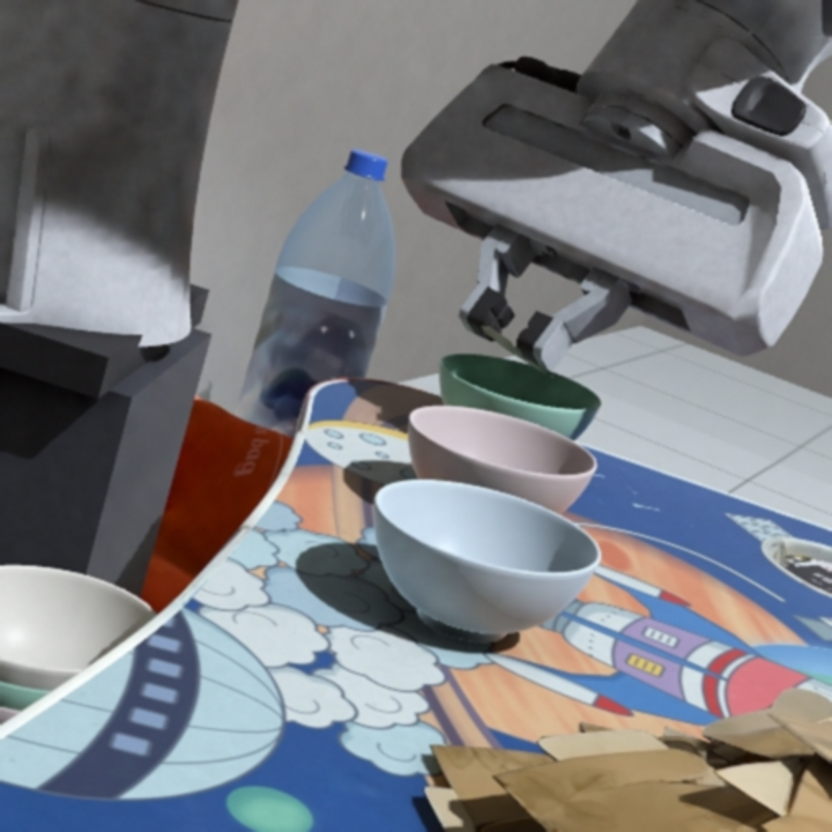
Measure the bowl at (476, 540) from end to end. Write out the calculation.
Real size ≈ 6.7 cm
Edges: (373, 530), (576, 597)
Size in pixels = sqrt((576 - 373)^2 + (597 - 530)^2) = 214 px
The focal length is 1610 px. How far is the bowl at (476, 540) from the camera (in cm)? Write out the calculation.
Distance from the camera = focal length * real size / size in pixels = 1610 * 6.7 / 214 = 50.4 cm
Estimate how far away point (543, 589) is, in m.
0.488
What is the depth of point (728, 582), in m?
0.653
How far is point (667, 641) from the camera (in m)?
0.567
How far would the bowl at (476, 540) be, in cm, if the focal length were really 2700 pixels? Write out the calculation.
Distance from the camera = focal length * real size / size in pixels = 2700 * 6.7 / 214 = 84.5 cm
